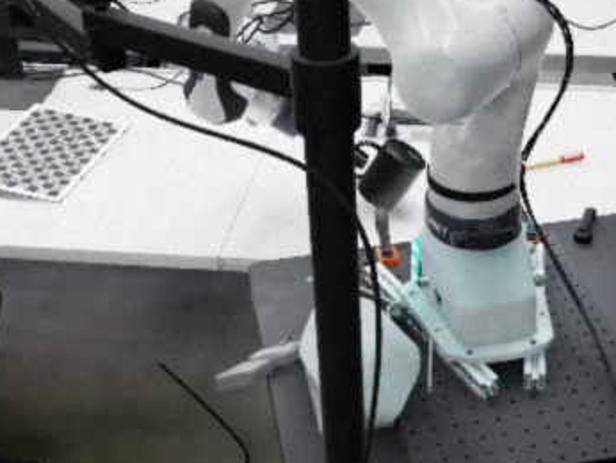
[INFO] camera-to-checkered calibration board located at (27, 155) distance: 6.9 ft.
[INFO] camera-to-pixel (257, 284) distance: 5.1 ft.
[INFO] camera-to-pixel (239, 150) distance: 6.9 ft.
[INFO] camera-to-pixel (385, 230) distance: 5.1 ft.
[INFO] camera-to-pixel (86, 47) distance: 2.7 ft.
